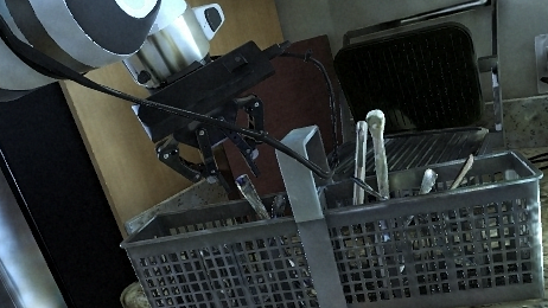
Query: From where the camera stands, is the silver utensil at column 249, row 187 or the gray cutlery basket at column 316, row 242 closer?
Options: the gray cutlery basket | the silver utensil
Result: the gray cutlery basket
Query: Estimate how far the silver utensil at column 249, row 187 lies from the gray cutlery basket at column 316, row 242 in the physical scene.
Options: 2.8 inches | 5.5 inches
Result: 5.5 inches
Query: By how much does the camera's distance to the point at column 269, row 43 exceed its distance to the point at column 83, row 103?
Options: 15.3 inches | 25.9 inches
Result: 15.3 inches
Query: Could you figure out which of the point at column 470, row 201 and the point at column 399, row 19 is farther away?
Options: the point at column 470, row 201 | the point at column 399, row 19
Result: the point at column 399, row 19
